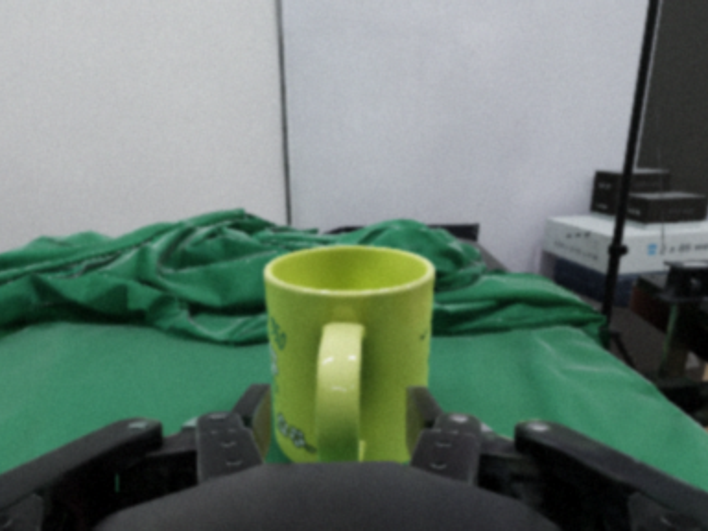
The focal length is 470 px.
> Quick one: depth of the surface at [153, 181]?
5 feet
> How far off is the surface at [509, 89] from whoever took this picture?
5 feet
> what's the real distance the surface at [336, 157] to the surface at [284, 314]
4 feet
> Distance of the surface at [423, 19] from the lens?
5 feet
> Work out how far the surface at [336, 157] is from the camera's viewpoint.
5 feet
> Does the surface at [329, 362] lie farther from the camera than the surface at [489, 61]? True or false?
false
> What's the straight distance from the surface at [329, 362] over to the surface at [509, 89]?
5 feet
